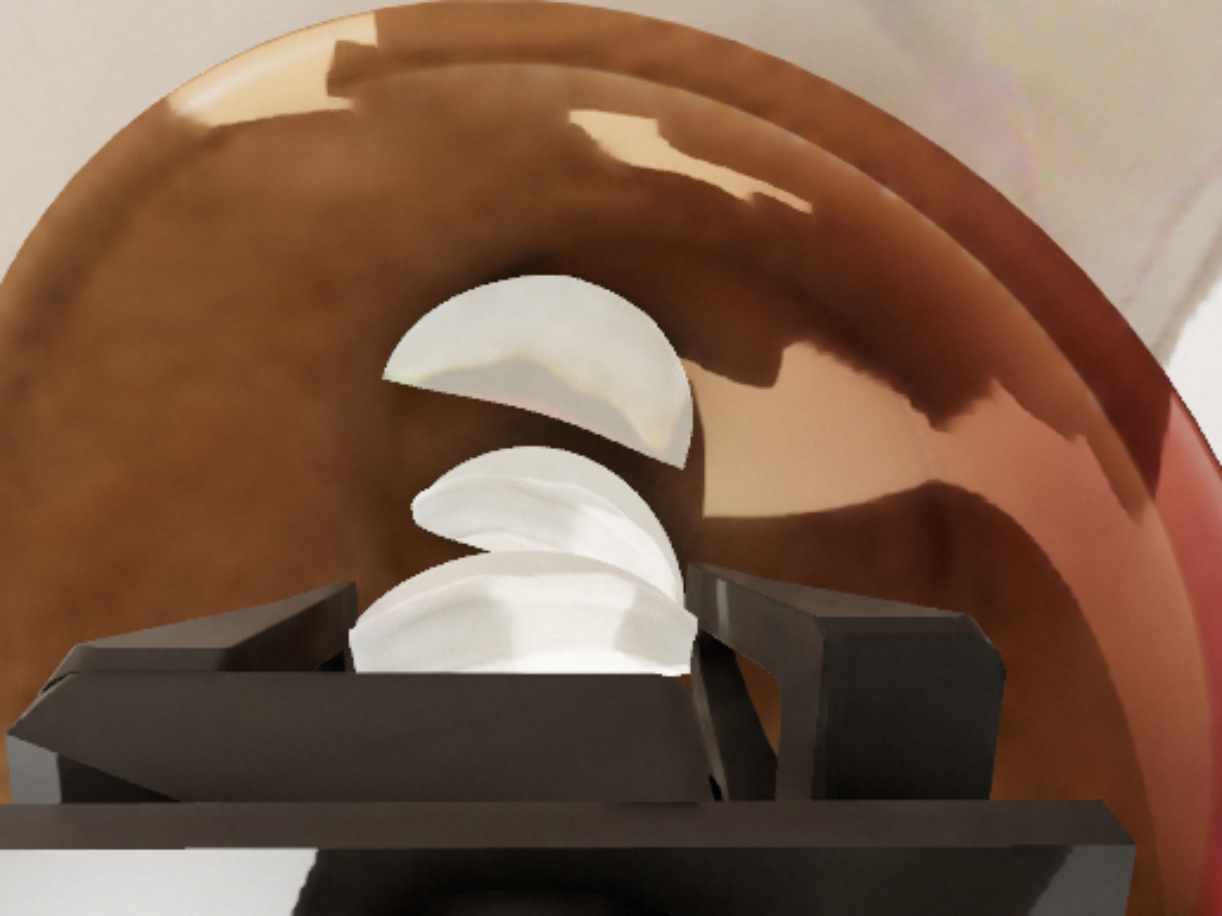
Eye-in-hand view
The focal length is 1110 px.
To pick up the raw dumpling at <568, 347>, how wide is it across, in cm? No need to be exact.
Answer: About 3 centimetres
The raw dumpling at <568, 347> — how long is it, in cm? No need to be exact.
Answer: About 6 centimetres
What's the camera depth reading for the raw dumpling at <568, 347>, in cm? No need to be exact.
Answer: About 22 centimetres
